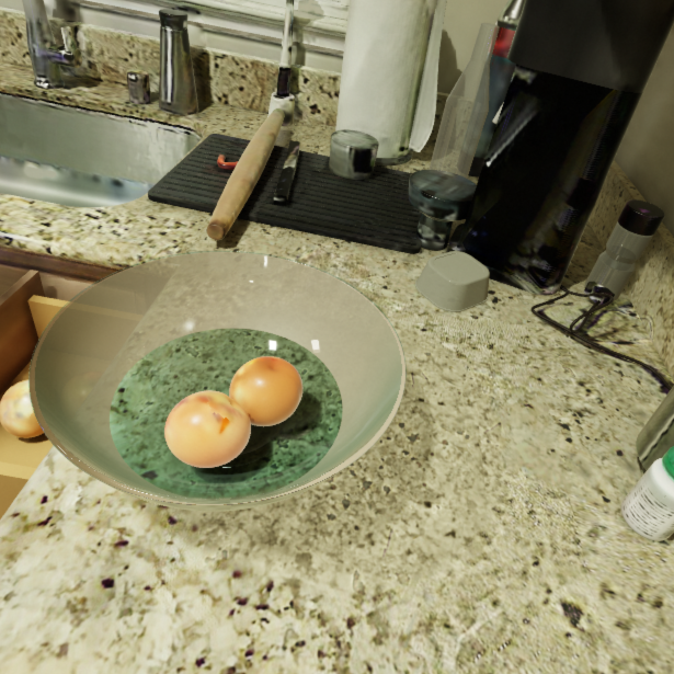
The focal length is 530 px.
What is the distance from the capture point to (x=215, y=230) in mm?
700

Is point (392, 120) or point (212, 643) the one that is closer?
point (212, 643)

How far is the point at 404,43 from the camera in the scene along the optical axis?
2.911 feet

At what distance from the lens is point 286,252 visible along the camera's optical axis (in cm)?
73.9

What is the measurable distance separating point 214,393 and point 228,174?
548mm

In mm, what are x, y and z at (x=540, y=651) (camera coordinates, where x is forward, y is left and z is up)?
(383, -147, -226)

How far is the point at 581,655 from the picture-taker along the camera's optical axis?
384 millimetres

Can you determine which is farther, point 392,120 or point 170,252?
point 392,120

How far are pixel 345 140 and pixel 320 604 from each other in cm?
73.5

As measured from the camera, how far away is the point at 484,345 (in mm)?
638

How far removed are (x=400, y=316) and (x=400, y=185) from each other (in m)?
0.371

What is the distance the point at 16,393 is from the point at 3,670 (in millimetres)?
361

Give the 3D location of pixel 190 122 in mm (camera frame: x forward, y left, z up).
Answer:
(1082, 302, 444)

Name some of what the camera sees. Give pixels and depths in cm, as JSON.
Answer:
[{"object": "black power cord", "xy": [600, 298], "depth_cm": 72.7}, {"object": "dark flared cylinder", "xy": [434, 189], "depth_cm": 73.3}, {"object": "black soda maker", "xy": [617, 22], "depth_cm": 53.3}, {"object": "translucent bottle", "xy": [463, 128], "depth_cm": 90.2}, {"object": "paper towel roll", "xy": [407, 29], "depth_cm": 87.3}]

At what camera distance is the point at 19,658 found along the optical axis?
0.348 meters

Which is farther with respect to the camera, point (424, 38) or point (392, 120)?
point (392, 120)

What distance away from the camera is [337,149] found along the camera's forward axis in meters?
0.897

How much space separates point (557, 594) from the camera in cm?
41.6
